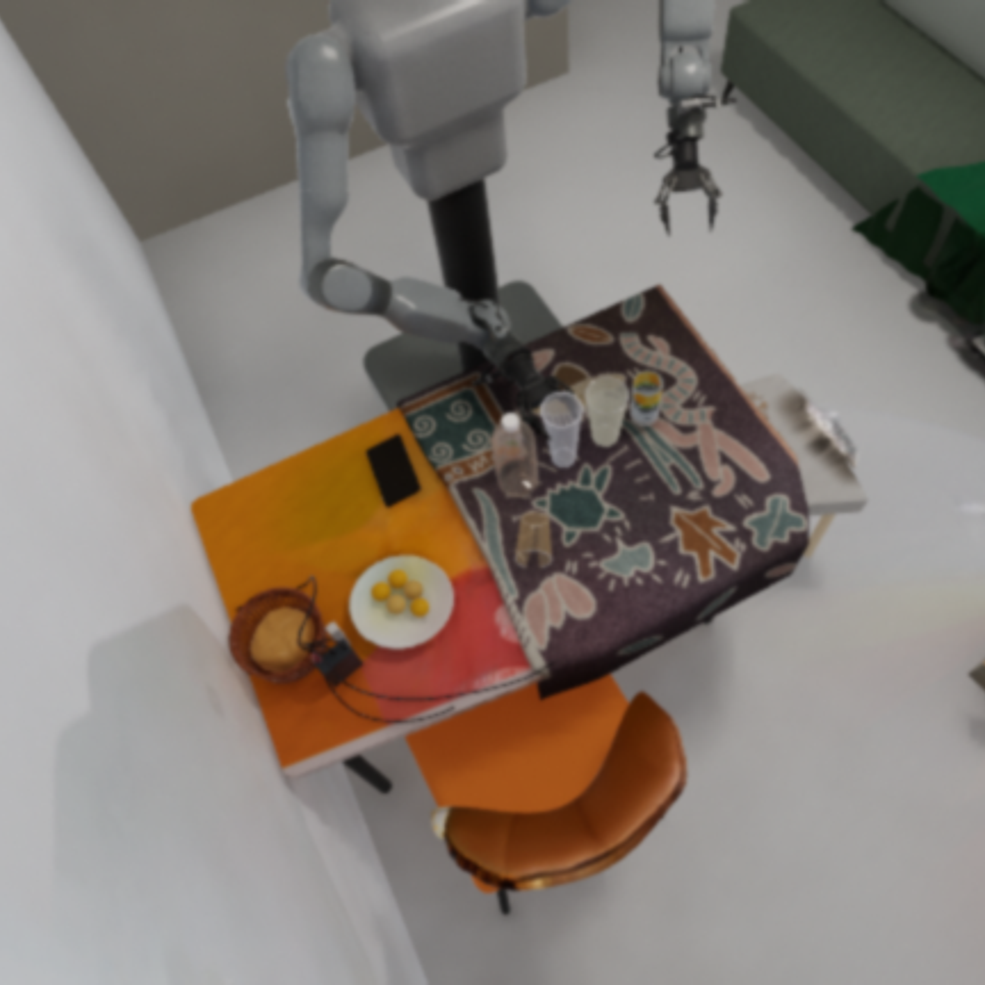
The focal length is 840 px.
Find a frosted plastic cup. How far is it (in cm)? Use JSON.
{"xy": [552, 413], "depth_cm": 164.1}
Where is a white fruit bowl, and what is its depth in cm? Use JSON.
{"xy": [365, 609], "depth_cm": 161.4}
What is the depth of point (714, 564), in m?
1.607
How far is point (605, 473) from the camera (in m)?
1.719
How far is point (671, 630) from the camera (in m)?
1.646
